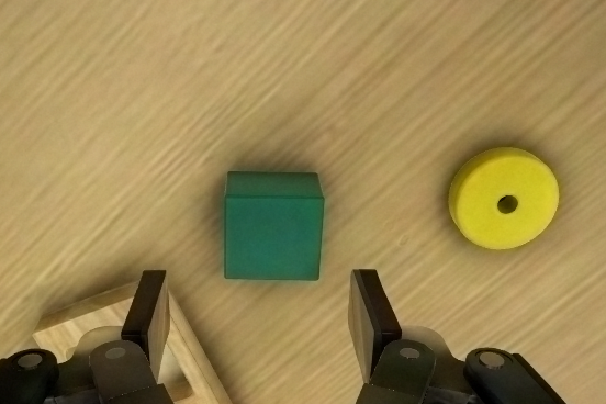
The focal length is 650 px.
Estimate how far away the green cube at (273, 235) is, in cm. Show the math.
True span ≈ 3.8 cm
Edges: (273, 279), (274, 172)
Span in the image = sqrt((274 - 273)^2 + (279 - 172)^2) = 107 px
Depth = focal length * true span / span in the image = 650 * 3.8 / 107 = 23.1 cm
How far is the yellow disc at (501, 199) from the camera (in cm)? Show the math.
True span ≈ 3.7 cm
Edges: (465, 236), (541, 160)
Span in the image = sqrt((541 - 465)^2 + (236 - 160)^2) = 107 px
Depth = focal length * true span / span in the image = 650 * 3.7 / 107 = 22.5 cm
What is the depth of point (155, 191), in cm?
24.0
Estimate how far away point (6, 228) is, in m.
0.246
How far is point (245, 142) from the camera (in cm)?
23.2
